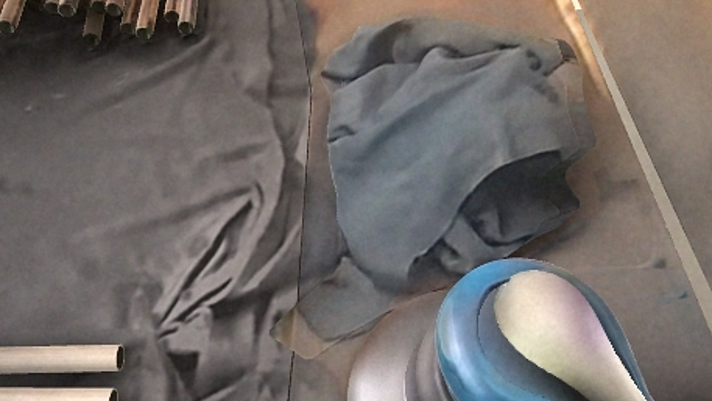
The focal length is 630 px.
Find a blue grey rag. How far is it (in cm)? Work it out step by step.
Location: (443, 134)
Edge pixels: (333, 178), (562, 224)
Size in pixels = √((562 − 333)² + (224 − 178)²) = 234 px
Real size ≈ 13.5 cm
Depth = focal length × real size ÷ size in pixels = 630 × 13.5 ÷ 234 = 36.3 cm
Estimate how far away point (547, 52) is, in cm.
39.6
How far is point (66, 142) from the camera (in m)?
0.419
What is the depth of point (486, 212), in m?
0.345
